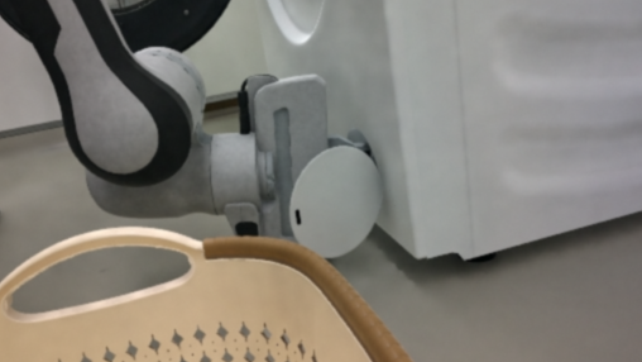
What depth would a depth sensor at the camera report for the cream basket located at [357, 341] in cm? 18.2 cm
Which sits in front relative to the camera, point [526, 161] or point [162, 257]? point [526, 161]
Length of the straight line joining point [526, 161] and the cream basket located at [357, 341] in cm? 34.1 cm
